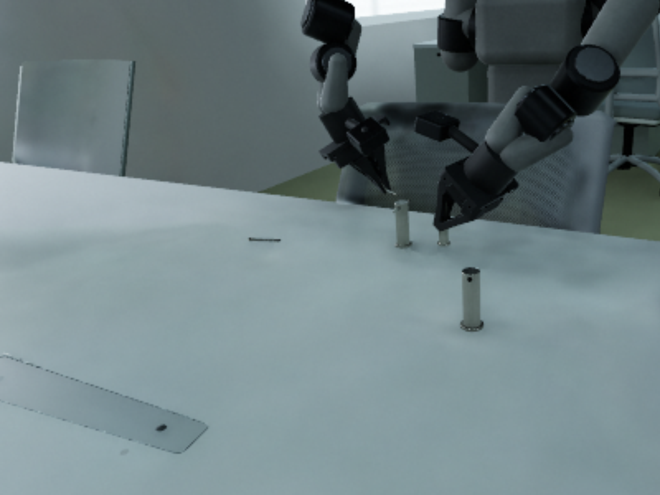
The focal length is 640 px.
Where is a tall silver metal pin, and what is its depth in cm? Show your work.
Pixel: (471, 307)
Edge pixels: (471, 267), (471, 331)
Size in the image = 331 − 267 = 64 px
Real size ≈ 6.8 cm
Distance = focal length × real size / size in the image = 640 × 6.8 / 64 = 68.0 cm
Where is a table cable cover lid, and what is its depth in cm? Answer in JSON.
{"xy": [126, 411], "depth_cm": 56.5}
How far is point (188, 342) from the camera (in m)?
0.678
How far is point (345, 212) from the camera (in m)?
1.059
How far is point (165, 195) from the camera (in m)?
1.210
